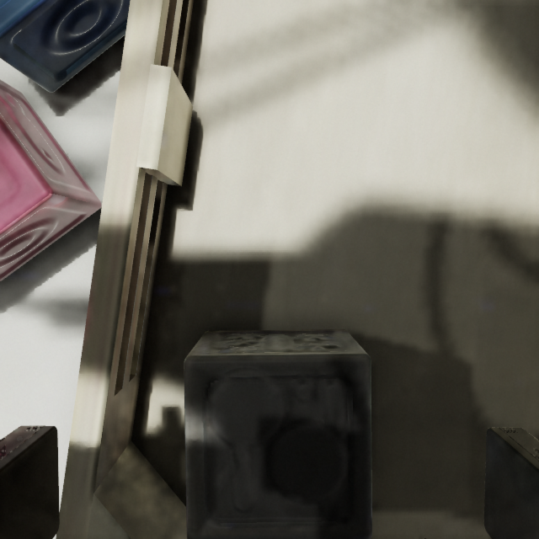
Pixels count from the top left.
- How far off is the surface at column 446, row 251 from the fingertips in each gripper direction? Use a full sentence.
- The TCP reaches the surface at column 446, row 251 after a tool-frame translation of 6.5 cm to the right, 4.2 cm up and 9.1 cm forward.
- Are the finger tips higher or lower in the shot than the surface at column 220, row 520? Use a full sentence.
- The finger tips are higher in the shot.
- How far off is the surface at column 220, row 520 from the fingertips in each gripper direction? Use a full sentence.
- The TCP reaches the surface at column 220, row 520 after a tool-frame translation of 1.5 cm to the left, 3.4 cm down and 3.8 cm forward.
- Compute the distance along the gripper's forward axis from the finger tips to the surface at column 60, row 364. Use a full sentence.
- Looking down the gripper's axis, the fingertips are behind the surface at column 60, row 364 by 9.8 cm.
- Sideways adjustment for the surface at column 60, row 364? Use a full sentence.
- Taken left-right from the claw, the surface at column 60, row 364 is located 8.1 cm to the left.
